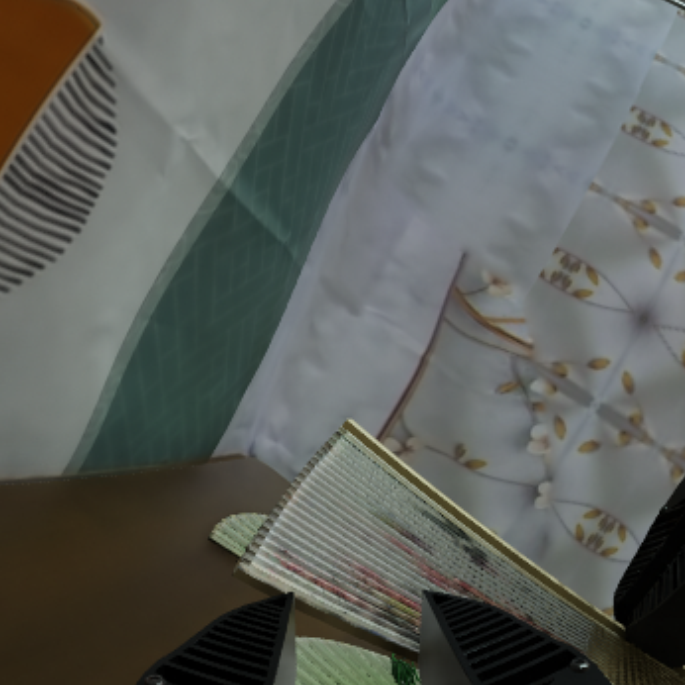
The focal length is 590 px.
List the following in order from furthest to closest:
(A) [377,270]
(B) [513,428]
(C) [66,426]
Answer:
(A) [377,270] → (B) [513,428] → (C) [66,426]

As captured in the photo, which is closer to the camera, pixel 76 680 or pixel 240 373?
pixel 76 680

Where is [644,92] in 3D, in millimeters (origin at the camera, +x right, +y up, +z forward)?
(462, 359, 750)

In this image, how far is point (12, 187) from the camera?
23.9 centimetres

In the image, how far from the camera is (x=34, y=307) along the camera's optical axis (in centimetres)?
28.8

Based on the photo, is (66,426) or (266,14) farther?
(66,426)

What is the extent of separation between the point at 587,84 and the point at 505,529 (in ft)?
2.116

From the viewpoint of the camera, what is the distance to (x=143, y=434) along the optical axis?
18.58 inches

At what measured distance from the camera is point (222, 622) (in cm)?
11.5

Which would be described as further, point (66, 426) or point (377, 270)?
point (377, 270)

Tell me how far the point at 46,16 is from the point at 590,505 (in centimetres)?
74.5

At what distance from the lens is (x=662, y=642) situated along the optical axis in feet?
0.482

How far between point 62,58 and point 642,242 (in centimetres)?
73.1

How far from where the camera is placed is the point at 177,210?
1.213ft

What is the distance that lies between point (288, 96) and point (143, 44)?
7.07 inches

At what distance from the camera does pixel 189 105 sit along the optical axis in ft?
1.051

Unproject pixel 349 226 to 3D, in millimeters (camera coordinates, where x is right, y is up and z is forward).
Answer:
(9, 154, 772)

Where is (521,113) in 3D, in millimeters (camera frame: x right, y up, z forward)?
(270, 331, 799)

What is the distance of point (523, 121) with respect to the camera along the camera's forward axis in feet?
2.613

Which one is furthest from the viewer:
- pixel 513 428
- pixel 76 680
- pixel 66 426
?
pixel 513 428

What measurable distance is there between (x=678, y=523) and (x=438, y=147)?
730 millimetres

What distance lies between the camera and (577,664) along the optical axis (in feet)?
0.301

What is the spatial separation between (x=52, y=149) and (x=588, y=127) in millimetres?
754
